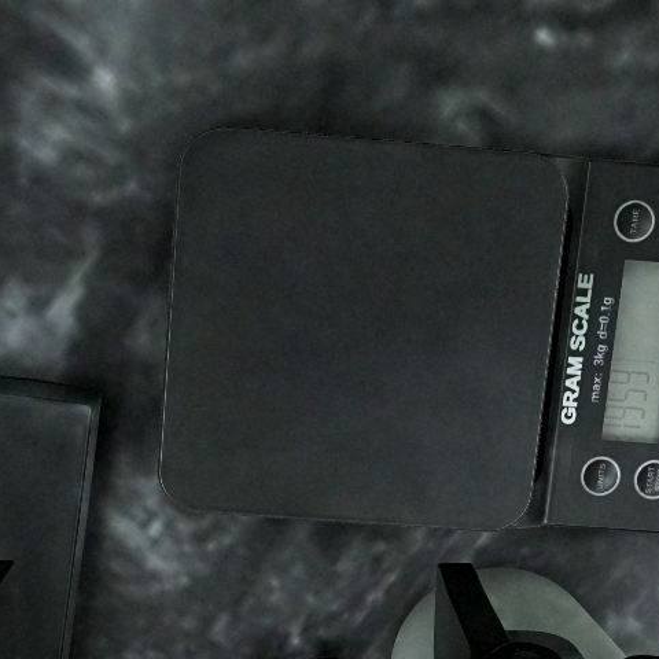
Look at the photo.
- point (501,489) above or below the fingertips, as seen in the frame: above
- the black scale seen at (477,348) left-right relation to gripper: right
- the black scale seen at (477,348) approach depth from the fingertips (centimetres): 10.4
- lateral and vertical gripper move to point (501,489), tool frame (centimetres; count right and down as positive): (+8.8, +1.2)
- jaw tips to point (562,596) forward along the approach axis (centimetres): 11.3
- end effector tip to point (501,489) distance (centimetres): 13.7
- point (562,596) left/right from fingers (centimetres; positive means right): +11.4
